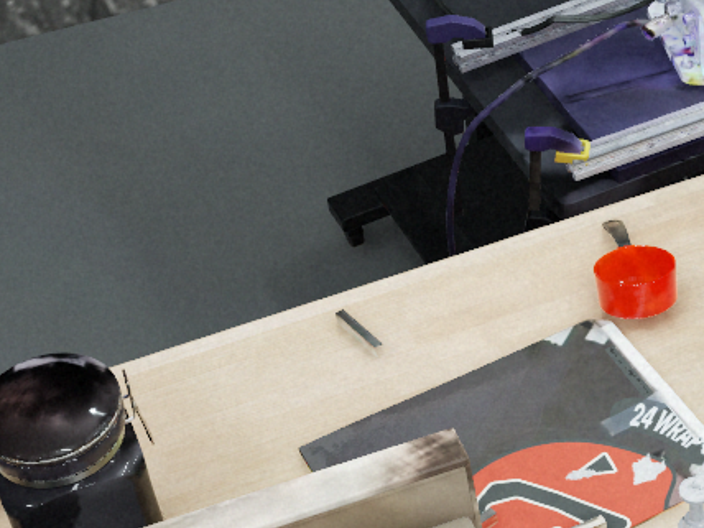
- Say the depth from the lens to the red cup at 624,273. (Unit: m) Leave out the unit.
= 1.73
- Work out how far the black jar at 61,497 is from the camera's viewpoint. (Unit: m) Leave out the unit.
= 1.46
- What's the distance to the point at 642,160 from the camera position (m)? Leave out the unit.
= 2.13
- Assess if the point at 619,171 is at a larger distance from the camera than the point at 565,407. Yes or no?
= Yes.
